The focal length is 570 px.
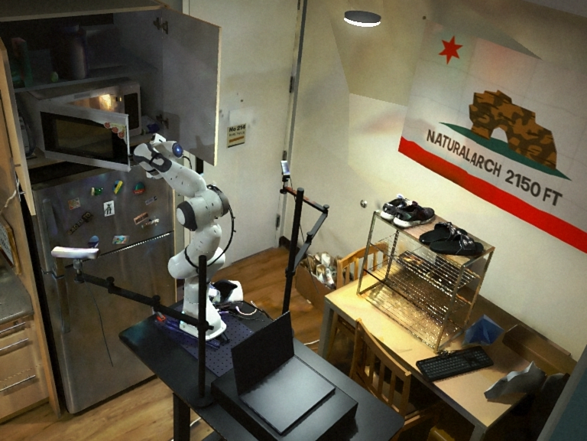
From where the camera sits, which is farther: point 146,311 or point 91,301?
point 146,311

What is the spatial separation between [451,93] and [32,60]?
2.362 metres

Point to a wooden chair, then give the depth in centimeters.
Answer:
(351, 256), 377.7 centimeters

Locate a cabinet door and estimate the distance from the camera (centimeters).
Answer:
[183,42], 272.8 centimeters

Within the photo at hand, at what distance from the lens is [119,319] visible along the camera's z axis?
3.408 m

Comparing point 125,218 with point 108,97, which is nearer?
point 108,97

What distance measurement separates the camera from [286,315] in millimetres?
2365

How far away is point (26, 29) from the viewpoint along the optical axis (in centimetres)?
293.4

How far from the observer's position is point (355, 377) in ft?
11.538

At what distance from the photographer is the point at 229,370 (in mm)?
2378

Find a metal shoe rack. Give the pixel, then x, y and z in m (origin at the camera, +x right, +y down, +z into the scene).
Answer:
(463, 260), at (0.884, 0.209, 2.961)

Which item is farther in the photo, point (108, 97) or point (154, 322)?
point (108, 97)

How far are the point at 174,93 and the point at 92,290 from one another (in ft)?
3.891

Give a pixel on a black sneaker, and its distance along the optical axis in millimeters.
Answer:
[391,207], 3169 millimeters

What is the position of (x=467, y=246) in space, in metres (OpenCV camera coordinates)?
(0.905, 0.133, 2.966)

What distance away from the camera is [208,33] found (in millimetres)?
2597

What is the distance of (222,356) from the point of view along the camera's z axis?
8.340ft

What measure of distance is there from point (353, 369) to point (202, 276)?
5.953ft

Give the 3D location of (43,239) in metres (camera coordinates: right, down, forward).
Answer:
(-1.235, 0.093, 2.819)

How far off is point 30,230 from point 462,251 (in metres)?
2.231

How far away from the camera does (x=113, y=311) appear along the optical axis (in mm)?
3347

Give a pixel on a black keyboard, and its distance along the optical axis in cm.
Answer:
[433, 371], 312.2 cm
